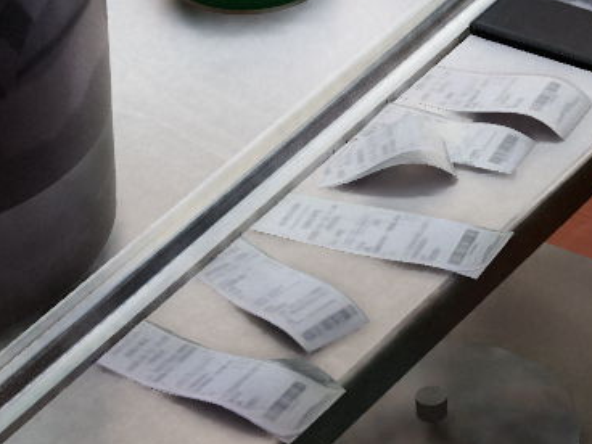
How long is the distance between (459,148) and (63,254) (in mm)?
339

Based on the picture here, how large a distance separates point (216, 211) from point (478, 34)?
1.066ft

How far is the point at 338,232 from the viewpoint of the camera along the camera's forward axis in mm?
2027

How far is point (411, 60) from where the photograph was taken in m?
2.213

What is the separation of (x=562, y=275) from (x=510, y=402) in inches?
18.92

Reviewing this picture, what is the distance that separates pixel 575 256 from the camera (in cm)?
309.4

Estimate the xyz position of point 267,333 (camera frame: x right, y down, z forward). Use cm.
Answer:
(-2.0, 7.9, 193.3)

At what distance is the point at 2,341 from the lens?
6.376ft

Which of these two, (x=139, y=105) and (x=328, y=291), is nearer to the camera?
(x=328, y=291)

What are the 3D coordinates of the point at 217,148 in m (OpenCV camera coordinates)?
(-0.061, -0.057, 2.132)

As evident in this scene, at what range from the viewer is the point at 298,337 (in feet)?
6.283

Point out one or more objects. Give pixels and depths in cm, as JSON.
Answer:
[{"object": "ticket", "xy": [293, 213], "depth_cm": 205.2}, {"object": "metal rail", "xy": [312, 142], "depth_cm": 212.3}]

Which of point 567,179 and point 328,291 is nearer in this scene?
point 328,291

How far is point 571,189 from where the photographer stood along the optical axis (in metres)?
2.088

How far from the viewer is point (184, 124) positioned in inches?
85.15

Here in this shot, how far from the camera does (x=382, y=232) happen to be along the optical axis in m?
2.020

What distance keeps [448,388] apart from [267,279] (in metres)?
0.676
